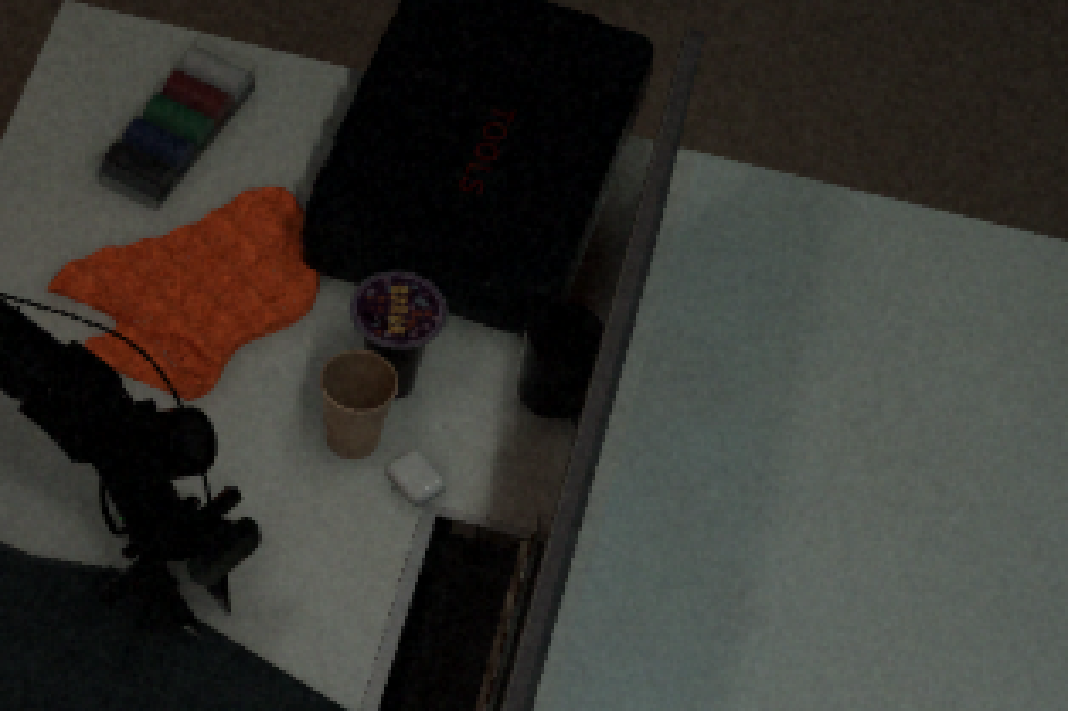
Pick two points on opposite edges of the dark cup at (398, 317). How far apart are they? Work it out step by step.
True span ≈ 9.1 cm
Edges: (373, 275), (422, 356)
Span in pixels = √((422 − 373)² + (356 − 275)²) = 95 px
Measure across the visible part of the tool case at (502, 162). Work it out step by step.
True span ≈ 27.8 cm
Edges: (350, 103), (605, 202)
Span in pixels = √((605 − 350)² + (202 − 103)²) = 274 px
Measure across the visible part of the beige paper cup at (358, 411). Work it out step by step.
True span ≈ 10.5 cm
Edges: (358, 351), (358, 459)
Span in pixels = 459 − 351 = 108 px
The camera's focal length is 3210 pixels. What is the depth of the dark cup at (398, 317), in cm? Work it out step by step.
Distance from the camera = focal length × true span / span in pixels = 3210 × 9.1 / 95 = 307.5 cm
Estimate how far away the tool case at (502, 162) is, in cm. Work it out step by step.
Distance from the camera = focal length × true span / span in pixels = 3210 × 27.8 / 274 = 325.7 cm
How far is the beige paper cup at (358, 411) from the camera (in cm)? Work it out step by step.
Distance from the camera = focal length × true span / span in pixels = 3210 × 10.5 / 108 = 312.1 cm
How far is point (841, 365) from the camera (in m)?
3.20
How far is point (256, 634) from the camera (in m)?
2.97
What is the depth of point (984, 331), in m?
3.23
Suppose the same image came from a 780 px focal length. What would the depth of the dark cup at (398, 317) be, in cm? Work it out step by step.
Distance from the camera = focal length × true span / span in pixels = 780 × 9.1 / 95 = 74.7 cm
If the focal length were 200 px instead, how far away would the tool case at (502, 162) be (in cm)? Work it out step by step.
Distance from the camera = focal length × true span / span in pixels = 200 × 27.8 / 274 = 20.3 cm
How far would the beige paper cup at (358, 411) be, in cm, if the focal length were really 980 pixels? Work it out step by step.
Distance from the camera = focal length × true span / span in pixels = 980 × 10.5 / 108 = 95.3 cm
